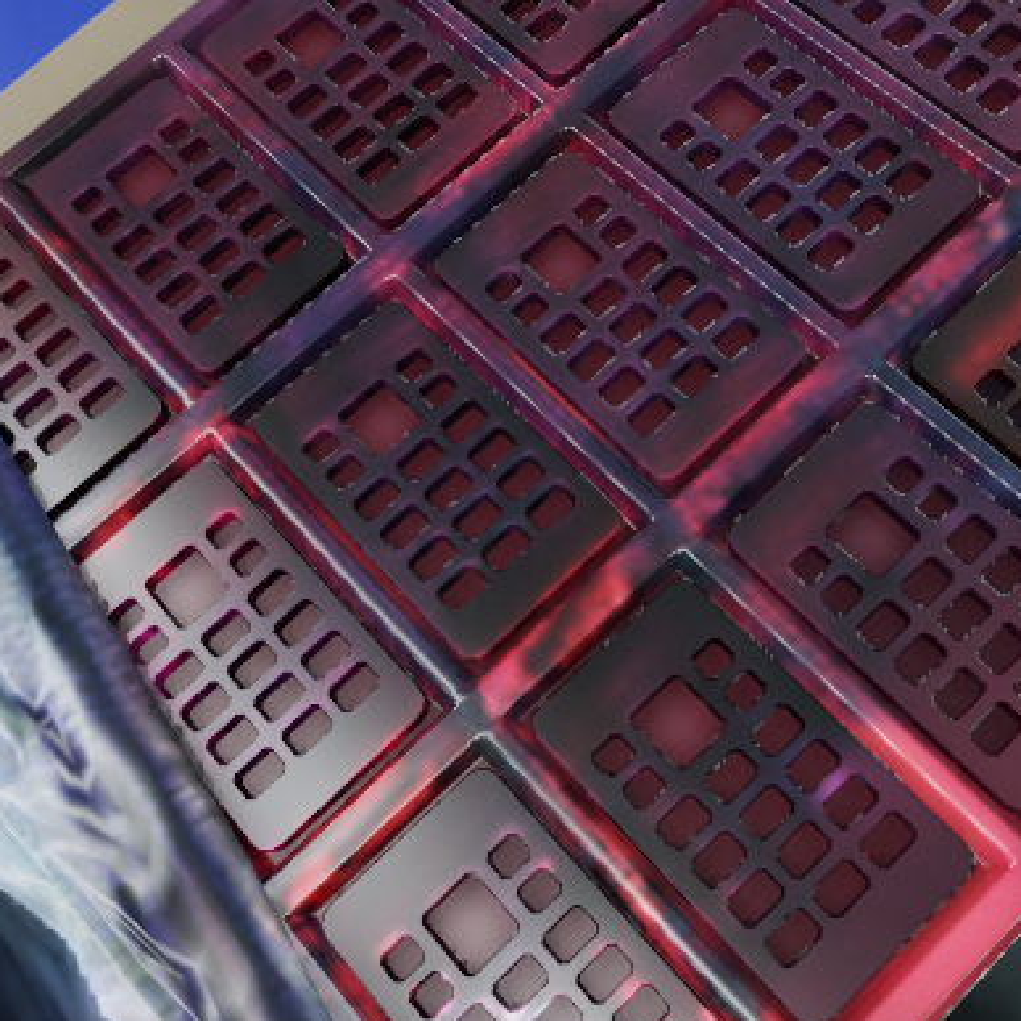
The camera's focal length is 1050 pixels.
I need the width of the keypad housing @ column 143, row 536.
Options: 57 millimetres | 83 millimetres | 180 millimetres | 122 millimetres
57 millimetres
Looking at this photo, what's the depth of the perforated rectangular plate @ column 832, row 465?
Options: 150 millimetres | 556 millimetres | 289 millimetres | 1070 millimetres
289 millimetres
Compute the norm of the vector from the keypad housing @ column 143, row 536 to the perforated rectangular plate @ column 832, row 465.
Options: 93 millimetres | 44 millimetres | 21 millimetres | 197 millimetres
197 millimetres
